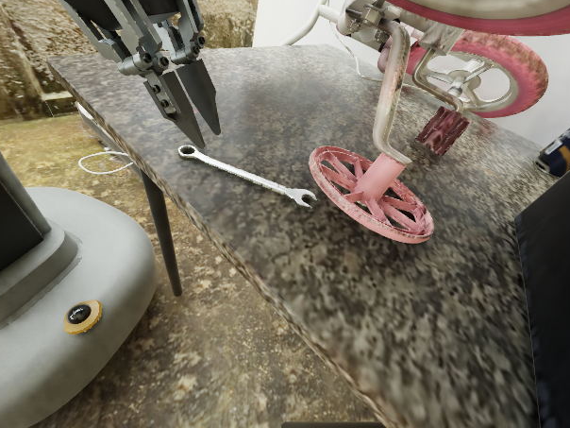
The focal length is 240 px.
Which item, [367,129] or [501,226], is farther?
[367,129]

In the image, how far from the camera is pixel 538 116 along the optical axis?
57.1 centimetres

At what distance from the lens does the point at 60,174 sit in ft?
3.431

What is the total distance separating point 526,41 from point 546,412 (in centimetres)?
73.5

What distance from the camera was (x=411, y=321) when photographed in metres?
0.174

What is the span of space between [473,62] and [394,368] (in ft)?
2.149

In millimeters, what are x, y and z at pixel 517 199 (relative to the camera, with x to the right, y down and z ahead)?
(322, -20, 335)

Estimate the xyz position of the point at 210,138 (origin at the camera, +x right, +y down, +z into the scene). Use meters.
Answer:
(-0.083, -0.084, 0.258)

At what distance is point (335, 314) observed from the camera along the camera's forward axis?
164mm

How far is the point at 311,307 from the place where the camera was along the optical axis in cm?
16.2

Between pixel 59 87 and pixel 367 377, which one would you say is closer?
pixel 367 377

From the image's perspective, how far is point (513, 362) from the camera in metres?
0.174

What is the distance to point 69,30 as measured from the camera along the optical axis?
1137mm

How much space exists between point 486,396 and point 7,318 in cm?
76.0

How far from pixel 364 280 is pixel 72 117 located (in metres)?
1.808

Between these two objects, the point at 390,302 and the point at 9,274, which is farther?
the point at 9,274

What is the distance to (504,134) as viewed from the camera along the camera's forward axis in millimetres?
514
